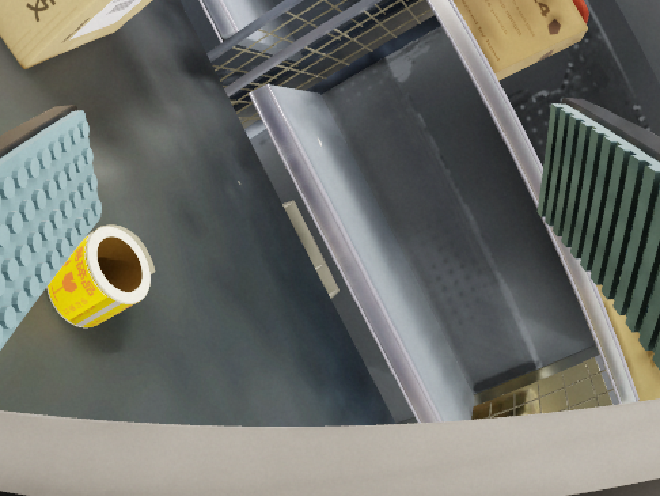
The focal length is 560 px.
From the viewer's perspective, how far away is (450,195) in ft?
3.391

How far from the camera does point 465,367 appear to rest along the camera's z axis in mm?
1092

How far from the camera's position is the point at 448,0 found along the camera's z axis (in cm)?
72.0

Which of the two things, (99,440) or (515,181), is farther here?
(515,181)

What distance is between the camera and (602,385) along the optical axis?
3.697 ft

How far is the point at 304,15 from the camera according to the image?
1.097 metres

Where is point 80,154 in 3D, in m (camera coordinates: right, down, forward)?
(-0.045, -0.017, 0.094)

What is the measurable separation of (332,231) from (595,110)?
0.752 meters

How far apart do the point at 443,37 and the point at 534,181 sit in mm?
396

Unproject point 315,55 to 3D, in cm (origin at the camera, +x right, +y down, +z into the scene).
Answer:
(-3.0, -39.8, 110.5)

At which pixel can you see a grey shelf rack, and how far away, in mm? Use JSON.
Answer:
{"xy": [389, 184], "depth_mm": 1066}

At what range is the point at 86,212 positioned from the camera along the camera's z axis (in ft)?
0.312

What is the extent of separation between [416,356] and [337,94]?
1.716 ft

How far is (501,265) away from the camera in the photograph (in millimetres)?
1029

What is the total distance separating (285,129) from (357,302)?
284 millimetres

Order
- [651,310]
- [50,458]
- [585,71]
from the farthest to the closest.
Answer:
1. [585,71]
2. [651,310]
3. [50,458]

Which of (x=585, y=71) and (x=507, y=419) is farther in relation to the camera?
(x=585, y=71)

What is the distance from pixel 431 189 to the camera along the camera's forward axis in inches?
41.06
